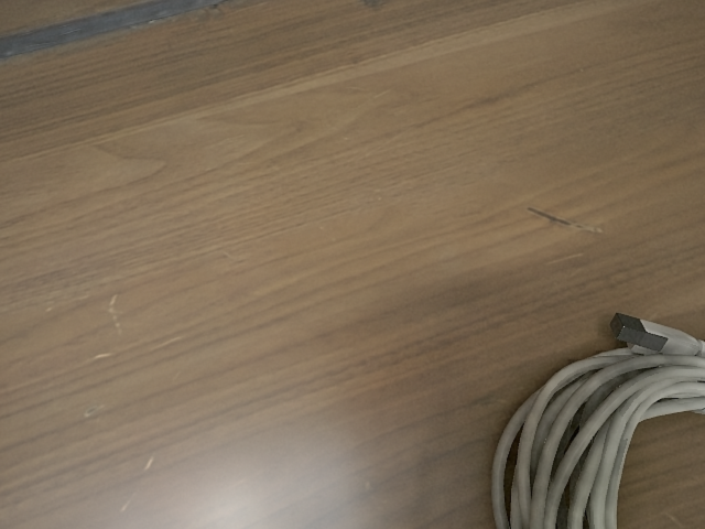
**Depth ordering question: the surface at 114,354 in front of the surface at 35,28 relative to the camera?**
yes

**What's the distance between the surface at 35,28 and the surface at 114,354? Use centimetres. Roughly is fine. Answer in a sentence.**
Measured point to point, the surface at 35,28 and the surface at 114,354 are 20cm apart.

**Distance of the surface at 567,280 from the lens? Use centimetres. Roughly is fine. Answer in a sentence.**
In this image, the depth of the surface at 567,280 is roughly 23cm.

